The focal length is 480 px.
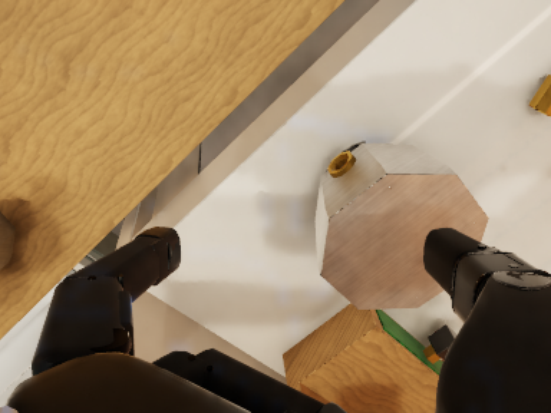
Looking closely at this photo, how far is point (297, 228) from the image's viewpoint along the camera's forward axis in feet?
0.919

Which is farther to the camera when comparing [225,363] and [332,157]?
[332,157]

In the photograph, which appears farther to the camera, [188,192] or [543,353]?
[188,192]

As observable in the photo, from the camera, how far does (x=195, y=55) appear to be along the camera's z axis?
0.939 ft

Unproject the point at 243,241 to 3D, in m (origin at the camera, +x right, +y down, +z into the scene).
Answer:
(-0.019, 0.020, 0.280)

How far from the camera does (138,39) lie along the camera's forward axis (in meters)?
0.278

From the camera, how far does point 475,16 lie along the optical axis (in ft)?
0.751

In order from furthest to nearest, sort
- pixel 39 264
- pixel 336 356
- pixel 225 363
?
pixel 39 264
pixel 336 356
pixel 225 363

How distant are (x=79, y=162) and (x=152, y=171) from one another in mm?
45

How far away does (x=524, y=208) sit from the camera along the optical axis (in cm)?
29.1

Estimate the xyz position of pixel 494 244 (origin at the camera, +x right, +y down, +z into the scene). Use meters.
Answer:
(0.140, 0.024, 0.303)

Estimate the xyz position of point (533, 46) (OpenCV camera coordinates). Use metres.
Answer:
(0.131, -0.081, 0.240)

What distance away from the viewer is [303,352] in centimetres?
31.7

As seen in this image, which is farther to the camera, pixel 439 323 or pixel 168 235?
pixel 439 323

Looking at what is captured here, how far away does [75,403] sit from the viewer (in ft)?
0.269

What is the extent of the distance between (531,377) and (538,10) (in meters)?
0.210

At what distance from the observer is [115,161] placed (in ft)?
1.032

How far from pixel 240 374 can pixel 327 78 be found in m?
0.162

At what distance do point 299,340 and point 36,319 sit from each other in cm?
39.2

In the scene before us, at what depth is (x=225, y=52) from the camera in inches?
11.31

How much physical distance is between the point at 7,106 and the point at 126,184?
3.20 inches

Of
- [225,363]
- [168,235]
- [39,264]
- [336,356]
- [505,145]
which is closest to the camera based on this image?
[225,363]

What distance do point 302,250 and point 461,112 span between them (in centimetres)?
11.8
